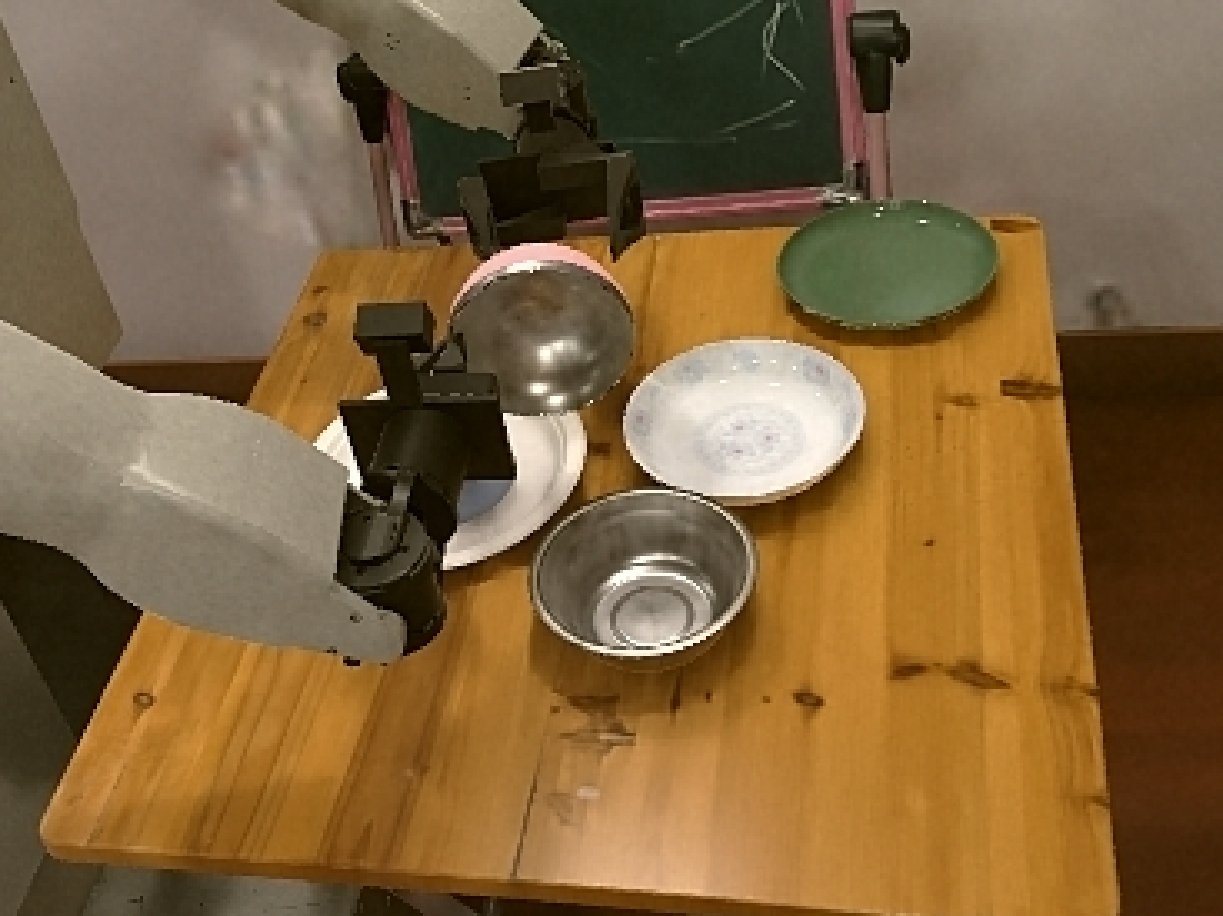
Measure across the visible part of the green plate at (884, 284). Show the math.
True span ≈ 18.0 cm
Edges: (777, 264), (998, 264)
Apparent span = 998 - 777 = 221 px
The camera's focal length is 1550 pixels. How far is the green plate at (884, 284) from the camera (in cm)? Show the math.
Depth = focal length · true span / apparent span = 1550 · 18.0 / 221 = 126.2 cm
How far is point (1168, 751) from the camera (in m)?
1.66
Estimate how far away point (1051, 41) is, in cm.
183.8
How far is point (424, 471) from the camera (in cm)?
90.9
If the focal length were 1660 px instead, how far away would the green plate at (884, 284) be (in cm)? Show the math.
Depth = focal length · true span / apparent span = 1660 · 18.0 / 221 = 135.2 cm
